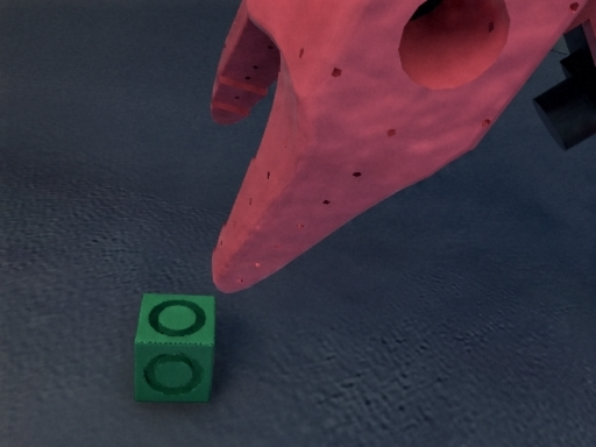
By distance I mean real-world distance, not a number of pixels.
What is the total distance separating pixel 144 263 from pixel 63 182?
74mm

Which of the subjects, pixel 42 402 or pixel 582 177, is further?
pixel 582 177

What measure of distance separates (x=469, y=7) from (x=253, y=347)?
14.1 cm

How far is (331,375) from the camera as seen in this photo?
0.648 feet

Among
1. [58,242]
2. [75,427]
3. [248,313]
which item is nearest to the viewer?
[75,427]

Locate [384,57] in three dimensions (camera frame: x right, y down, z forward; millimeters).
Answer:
(11, -22, 80)

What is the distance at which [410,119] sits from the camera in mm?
88

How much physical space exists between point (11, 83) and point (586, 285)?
1.110 feet

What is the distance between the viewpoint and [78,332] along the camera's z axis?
0.199 meters

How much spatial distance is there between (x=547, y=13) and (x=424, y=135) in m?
0.023

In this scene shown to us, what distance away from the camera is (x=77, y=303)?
0.211 metres

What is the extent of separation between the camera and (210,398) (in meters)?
0.179

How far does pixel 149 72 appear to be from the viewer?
16.67 inches

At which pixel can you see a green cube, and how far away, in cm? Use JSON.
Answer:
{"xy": [182, 332], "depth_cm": 17.2}

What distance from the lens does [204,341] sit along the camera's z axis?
168 mm

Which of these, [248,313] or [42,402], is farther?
[248,313]

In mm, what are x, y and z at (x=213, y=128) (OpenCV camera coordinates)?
(-49, -55, 356)

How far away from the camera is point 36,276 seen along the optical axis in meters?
0.220
